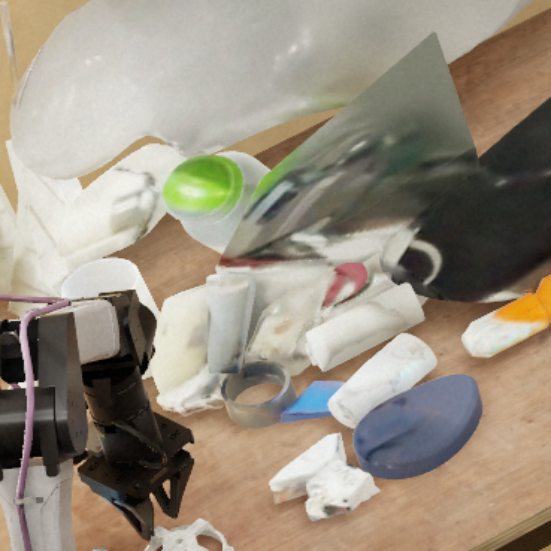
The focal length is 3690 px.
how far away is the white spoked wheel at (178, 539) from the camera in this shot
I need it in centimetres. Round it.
Around 359 centimetres.
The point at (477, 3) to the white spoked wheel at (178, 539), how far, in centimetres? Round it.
Around 77 centimetres.
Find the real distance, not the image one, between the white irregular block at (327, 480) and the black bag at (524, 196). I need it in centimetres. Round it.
Around 40 centimetres.
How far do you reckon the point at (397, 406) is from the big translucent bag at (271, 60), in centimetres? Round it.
Around 46 centimetres.
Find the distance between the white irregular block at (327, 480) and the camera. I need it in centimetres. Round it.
Around 362 centimetres.
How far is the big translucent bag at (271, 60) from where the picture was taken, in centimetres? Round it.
Around 394 centimetres.
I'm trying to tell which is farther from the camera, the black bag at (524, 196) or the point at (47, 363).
The black bag at (524, 196).
